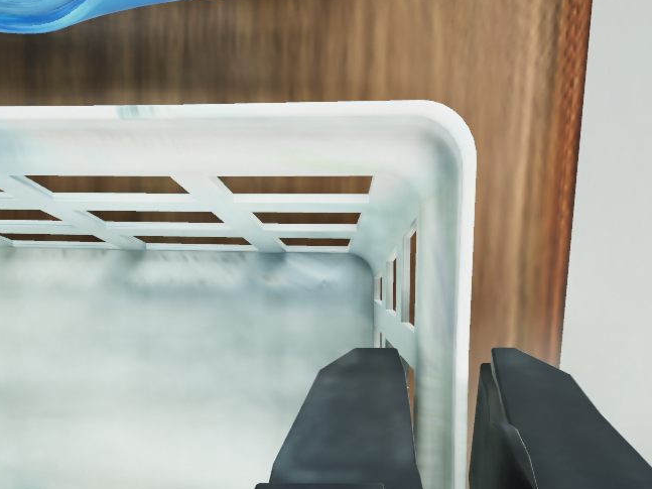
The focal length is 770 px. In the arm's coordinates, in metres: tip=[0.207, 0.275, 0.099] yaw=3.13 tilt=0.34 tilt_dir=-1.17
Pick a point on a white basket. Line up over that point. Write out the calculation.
White basket: at (121, 388)
Where the gripper would land: (445, 363)
Gap right in the image ≈ -0.073 m
Gap up in the image ≈ -0.008 m
Image right, in the arm's axes = (cos(yaw), sin(yaw)) = (cos(3.13), sin(3.13)) = (-1.000, 0.012)
Image up, in the arm's axes = (-sin(yaw), cos(yaw)) = (-0.012, -1.000)
Move = gap right × image right + gap up × image up = -0.073 × (-1.000, 0.012) + (-0.008) × (-0.012, -1.000) = (0.073, 0.007) m
New position = tip + move = (0.207, 0.275) + (0.073, 0.007) = (0.280, 0.282) m
Length of the move = √(0.073² + 0.007²) = 0.073 m
Lined up to begin with (within 0.02 m)? 0.073 ≥ 0.02, so no
